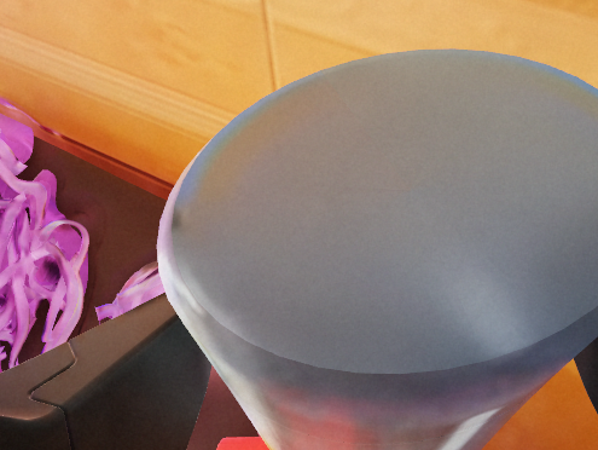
[INFO] pixel (436, 257) depth value (cm): 6.7
[INFO] more distant: pixel (278, 416) or pixel (443, 351): pixel (278, 416)
[INFO] pixel (495, 407) z-depth (cm): 7.7
[INFO] camera-to-pixel (127, 330) distance (cm): 8.1
[INFO] pixel (450, 362) depth from viewpoint (cm): 6.2
[INFO] direct distance pixel (436, 257)–pixel (450, 362) (cm): 1.2
[INFO] pixel (480, 293) range from camera (cm): 6.4
[INFO] pixel (127, 330) to pixel (278, 416) straight line (cm): 2.5
